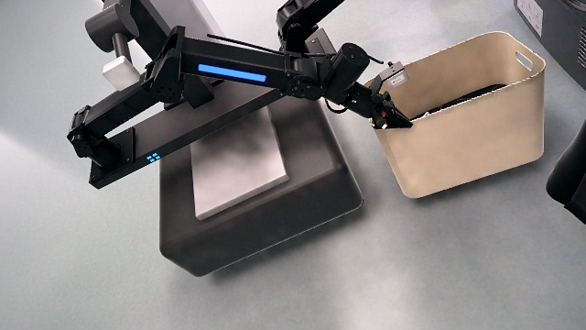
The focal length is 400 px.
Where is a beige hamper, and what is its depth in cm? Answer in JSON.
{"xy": [477, 129], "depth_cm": 85.3}
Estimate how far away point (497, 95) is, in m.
0.80
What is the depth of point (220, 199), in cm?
93.9
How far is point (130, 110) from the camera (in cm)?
79.9
